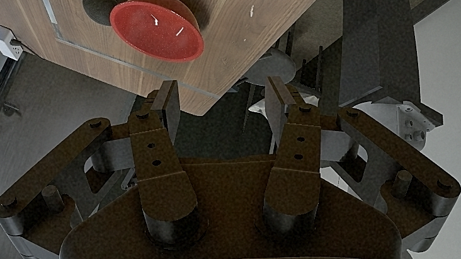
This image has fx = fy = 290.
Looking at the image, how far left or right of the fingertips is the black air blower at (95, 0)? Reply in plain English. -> The lateral move that lines the hand up with the black air blower is 20.3 cm to the left.
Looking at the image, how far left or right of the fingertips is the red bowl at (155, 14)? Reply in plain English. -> The lateral move that lines the hand up with the red bowl is 10.7 cm to the left.
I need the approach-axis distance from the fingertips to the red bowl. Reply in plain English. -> Ignoring sideways offset, the red bowl is ahead of the fingertips along the gripper's pointing direction by 37.5 cm.
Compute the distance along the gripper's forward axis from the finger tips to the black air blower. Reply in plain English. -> Moving straight along its axis, the tool tip reaches the level of the black air blower after 33.4 cm.
